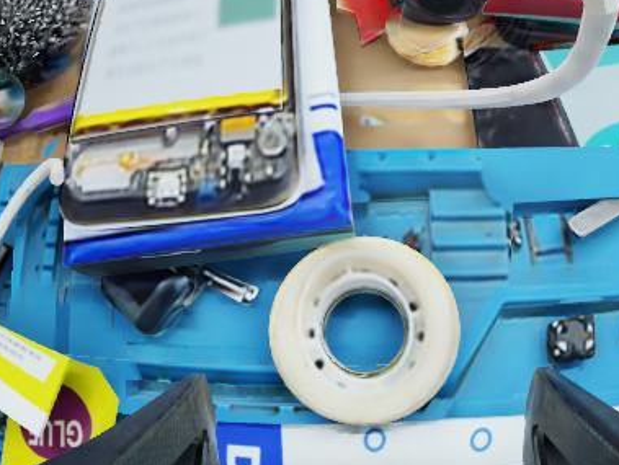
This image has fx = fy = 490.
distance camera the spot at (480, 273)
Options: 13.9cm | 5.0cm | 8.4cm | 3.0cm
13.9cm
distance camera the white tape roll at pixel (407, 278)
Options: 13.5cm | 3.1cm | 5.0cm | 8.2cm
13.5cm
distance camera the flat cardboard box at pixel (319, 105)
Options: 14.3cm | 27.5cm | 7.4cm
14.3cm
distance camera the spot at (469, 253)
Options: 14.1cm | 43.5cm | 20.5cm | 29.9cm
14.1cm
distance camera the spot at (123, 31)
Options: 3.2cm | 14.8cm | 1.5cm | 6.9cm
14.8cm
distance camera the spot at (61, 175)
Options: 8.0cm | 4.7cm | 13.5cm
13.5cm
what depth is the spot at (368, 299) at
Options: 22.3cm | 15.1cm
15.1cm
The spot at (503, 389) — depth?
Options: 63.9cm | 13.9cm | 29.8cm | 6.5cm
13.9cm
